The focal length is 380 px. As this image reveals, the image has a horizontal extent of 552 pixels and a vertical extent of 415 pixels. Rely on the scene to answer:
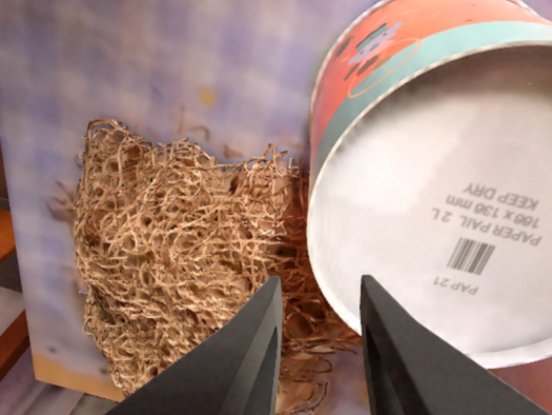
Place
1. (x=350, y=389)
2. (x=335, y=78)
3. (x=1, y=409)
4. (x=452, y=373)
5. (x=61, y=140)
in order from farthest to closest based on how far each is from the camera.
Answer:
(x=1, y=409), (x=350, y=389), (x=61, y=140), (x=335, y=78), (x=452, y=373)

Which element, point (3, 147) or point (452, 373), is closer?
point (452, 373)

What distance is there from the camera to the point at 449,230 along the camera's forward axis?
13.7 cm

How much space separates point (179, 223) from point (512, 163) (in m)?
0.200

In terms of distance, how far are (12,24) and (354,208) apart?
0.866 feet

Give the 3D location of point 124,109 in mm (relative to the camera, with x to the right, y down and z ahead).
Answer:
(-104, -68, 286)

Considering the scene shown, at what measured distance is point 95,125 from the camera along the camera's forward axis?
0.291 metres

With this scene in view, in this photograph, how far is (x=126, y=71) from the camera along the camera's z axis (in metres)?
0.272

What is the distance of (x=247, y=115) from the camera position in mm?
269

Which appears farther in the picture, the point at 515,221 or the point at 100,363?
the point at 100,363

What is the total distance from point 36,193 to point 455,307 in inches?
12.97

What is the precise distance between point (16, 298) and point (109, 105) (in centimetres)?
154.2

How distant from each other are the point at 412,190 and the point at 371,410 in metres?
0.074

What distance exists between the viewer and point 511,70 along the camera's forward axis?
109mm

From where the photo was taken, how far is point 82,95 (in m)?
0.288

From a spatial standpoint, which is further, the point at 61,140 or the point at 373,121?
the point at 61,140

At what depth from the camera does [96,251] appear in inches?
11.17

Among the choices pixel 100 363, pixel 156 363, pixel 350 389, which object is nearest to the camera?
pixel 156 363

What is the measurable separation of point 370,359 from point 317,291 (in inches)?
7.16

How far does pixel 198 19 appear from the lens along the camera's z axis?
0.246m

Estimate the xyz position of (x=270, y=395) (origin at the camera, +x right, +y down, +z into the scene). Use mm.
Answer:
(-1, 47, 96)

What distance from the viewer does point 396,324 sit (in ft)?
0.249

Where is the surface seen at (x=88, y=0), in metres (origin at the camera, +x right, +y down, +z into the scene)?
(-0.112, -0.126, 0.255)
